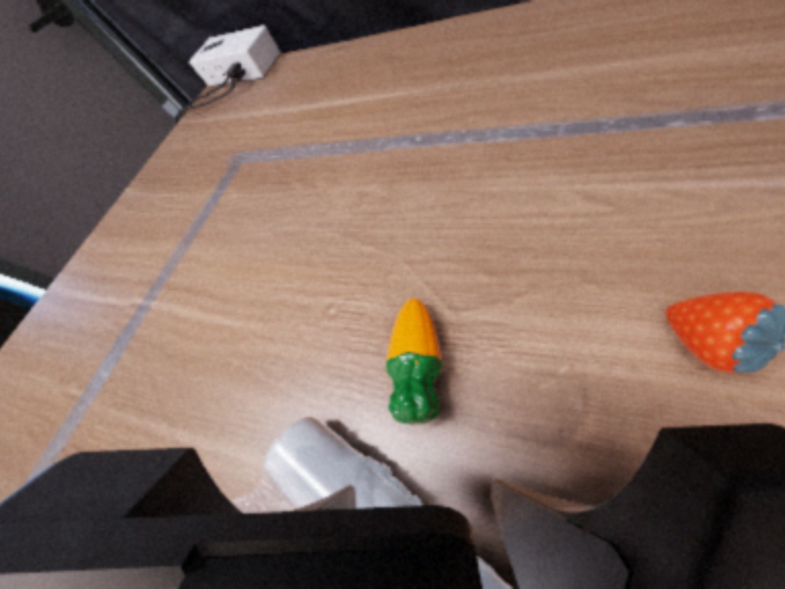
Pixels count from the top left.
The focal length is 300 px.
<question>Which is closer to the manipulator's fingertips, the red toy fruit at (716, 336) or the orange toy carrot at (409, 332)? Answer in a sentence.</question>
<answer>Go with the orange toy carrot.</answer>
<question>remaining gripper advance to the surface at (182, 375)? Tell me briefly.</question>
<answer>Approximately 6.0 in.</answer>
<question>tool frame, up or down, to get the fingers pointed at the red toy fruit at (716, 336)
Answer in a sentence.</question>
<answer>It's up.</answer>
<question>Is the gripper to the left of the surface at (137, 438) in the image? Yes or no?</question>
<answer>No</answer>
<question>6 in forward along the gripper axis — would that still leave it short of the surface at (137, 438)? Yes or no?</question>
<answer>No</answer>
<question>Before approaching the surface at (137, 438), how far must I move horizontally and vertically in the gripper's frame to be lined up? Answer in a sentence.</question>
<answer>The gripper should go 9.9 in to the left and 3.0 in down.</answer>
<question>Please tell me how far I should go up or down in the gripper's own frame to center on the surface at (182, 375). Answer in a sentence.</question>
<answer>The up/down offset of the surface at (182, 375) from the tool axis, in the gripper's frame, is 1.3 in down.</answer>
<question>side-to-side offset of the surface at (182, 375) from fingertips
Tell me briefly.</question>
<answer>Roughly 8.8 in to the left.</answer>
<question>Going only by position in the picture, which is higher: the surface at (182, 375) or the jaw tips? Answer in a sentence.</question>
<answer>The surface at (182, 375) is higher in the picture.</answer>
